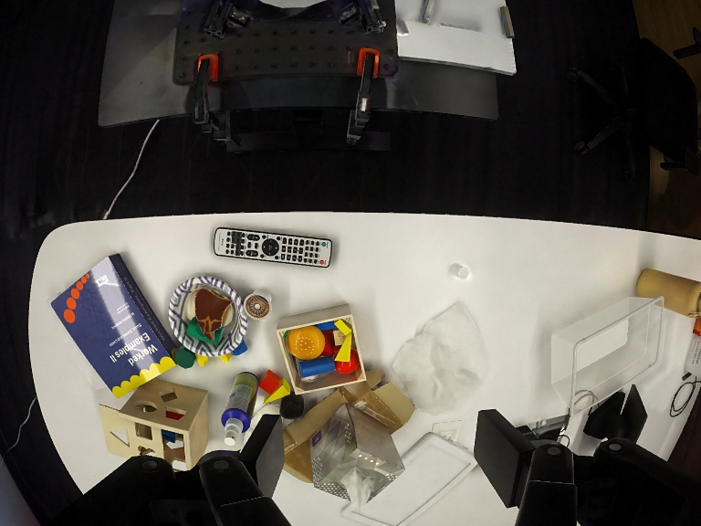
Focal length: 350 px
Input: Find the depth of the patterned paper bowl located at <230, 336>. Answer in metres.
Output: Around 0.601 m.
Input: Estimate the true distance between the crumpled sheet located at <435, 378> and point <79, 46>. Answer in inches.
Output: Around 77.7 in.
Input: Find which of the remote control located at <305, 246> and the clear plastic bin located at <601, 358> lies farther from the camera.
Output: The clear plastic bin.
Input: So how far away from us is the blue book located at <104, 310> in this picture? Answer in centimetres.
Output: Around 53.4 cm.
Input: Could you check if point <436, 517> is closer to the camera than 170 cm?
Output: Yes.
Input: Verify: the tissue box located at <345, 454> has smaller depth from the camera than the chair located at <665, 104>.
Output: Yes.
